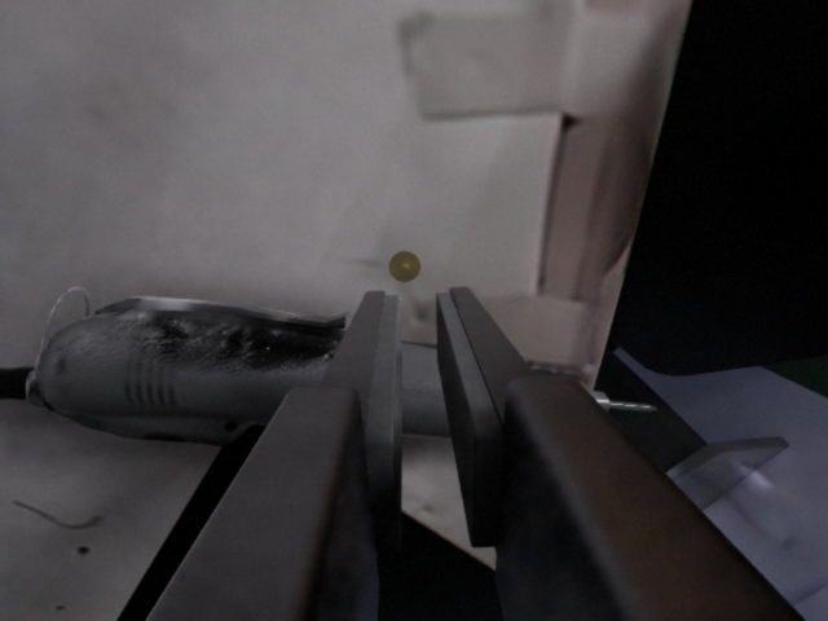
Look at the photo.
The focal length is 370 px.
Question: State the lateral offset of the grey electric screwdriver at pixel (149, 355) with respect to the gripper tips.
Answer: About 8.5 centimetres to the left.

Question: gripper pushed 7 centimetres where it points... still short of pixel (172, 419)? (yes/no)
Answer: no

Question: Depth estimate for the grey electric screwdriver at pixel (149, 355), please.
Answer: It's roughly 11.8 centimetres from the lens.

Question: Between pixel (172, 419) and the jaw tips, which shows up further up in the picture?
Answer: In the picture, the jaw tips appear further up.

